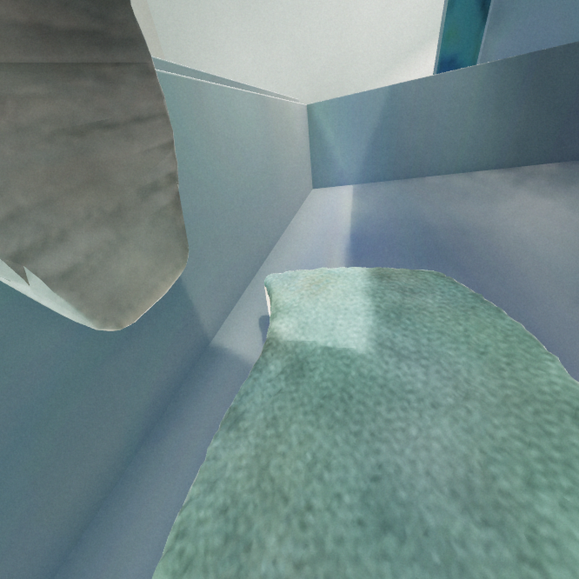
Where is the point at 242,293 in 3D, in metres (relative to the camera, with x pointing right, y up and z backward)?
(-0.030, -0.001, -0.135)

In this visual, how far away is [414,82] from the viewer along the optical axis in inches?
9.94

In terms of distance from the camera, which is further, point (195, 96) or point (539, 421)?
point (195, 96)

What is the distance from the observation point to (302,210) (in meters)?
0.257

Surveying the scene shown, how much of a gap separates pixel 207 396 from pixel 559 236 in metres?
0.209

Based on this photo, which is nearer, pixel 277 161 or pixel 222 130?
pixel 222 130

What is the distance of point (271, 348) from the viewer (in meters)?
0.066

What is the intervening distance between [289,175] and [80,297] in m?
0.220

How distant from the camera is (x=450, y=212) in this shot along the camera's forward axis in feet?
0.644

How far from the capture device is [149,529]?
0.057 m

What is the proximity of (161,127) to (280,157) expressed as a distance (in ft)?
0.579

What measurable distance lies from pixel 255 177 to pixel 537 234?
0.176 meters

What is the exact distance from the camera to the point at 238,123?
0.122m

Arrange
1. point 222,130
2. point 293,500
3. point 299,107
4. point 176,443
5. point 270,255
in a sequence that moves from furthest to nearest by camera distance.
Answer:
point 299,107
point 270,255
point 222,130
point 176,443
point 293,500

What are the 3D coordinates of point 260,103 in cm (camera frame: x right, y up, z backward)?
(-2.1, 12.6, -14.9)

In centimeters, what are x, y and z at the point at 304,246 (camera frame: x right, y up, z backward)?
(0.9, 3.5, -18.0)

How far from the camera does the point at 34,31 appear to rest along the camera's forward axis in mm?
22

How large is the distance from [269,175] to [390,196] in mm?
152

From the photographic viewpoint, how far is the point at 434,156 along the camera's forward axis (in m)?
0.288

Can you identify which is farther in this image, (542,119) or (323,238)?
(542,119)

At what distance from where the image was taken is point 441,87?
0.251 meters

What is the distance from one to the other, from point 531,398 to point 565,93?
0.358m

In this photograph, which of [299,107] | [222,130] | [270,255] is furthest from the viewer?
[299,107]
